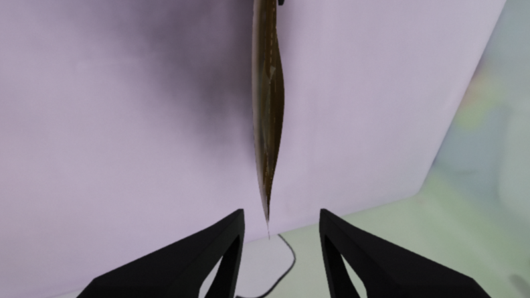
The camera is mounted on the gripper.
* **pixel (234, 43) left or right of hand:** left
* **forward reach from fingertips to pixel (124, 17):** 4.5 inches
